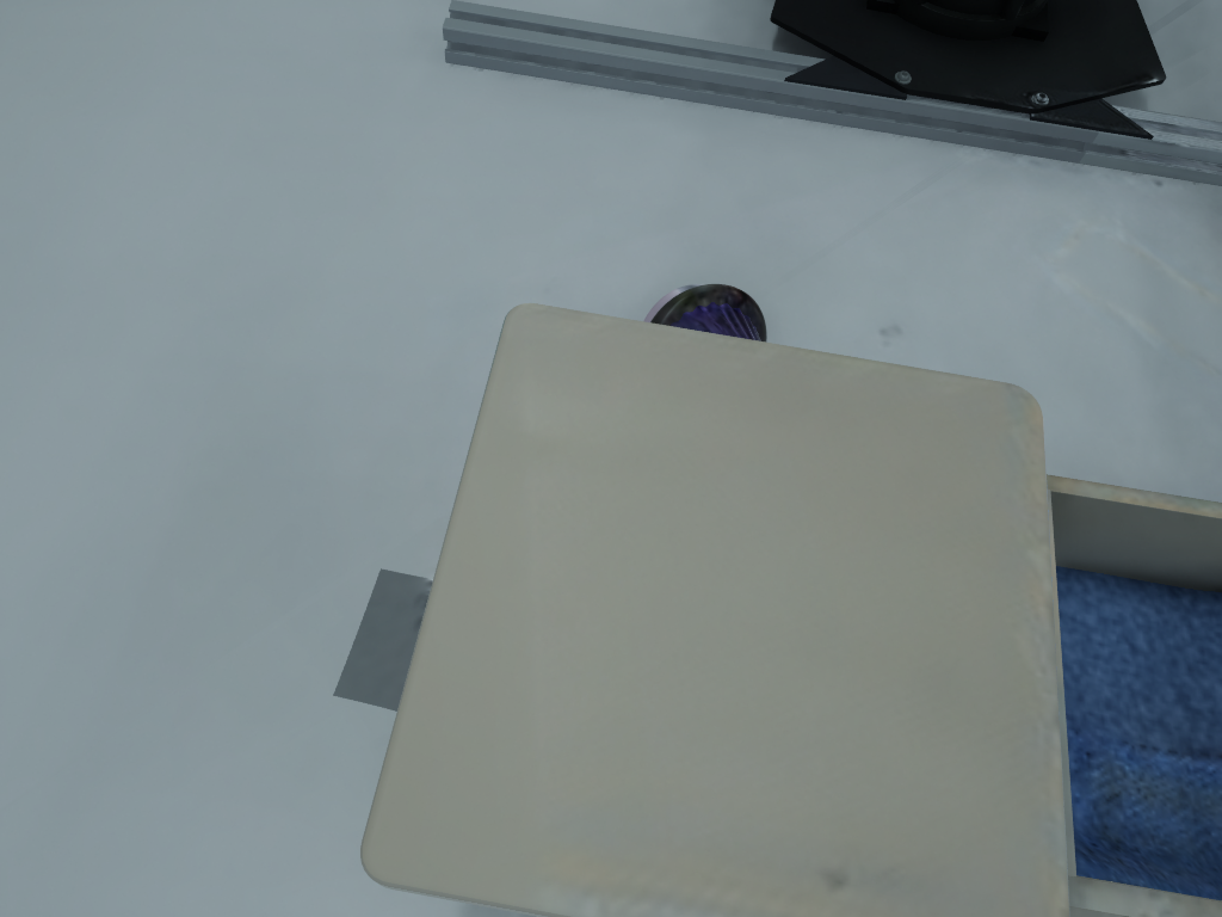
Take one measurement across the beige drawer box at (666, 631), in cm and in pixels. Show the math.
Actual size ≈ 14.7 cm
Endpoints: (429, 592), (1058, 697)
Apparent size = sqrt((1058 - 429)^2 + (697 - 592)^2) = 638 px
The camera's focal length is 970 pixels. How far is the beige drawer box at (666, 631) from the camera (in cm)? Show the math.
Distance from the camera = focal length * actual size / apparent size = 970 * 14.7 / 638 = 22.3 cm
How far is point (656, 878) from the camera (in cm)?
19.8
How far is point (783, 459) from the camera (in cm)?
24.8
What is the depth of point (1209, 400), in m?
0.398
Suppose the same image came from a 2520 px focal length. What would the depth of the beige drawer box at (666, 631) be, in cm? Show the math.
Distance from the camera = focal length * actual size / apparent size = 2520 * 14.7 / 638 = 58.1 cm
